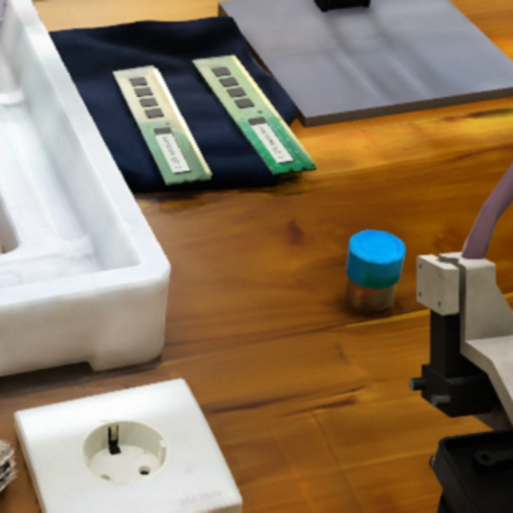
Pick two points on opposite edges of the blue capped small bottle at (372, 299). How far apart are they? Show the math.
True size ≈ 2.5 cm
Edge pixels: (345, 296), (393, 302)
Apparent size = √((393 − 345)² + (302 − 296)²) = 48 px
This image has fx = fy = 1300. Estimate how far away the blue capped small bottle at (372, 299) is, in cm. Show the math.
Distance from the camera = focal length × true size ÷ apparent size = 1300 × 2.5 ÷ 48 = 67.7 cm
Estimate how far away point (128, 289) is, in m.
0.617
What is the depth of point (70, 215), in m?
0.707
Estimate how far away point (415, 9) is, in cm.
96.1
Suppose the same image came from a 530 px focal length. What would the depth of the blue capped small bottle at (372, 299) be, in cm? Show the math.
Distance from the camera = focal length × true size ÷ apparent size = 530 × 2.5 ÷ 48 = 27.6 cm
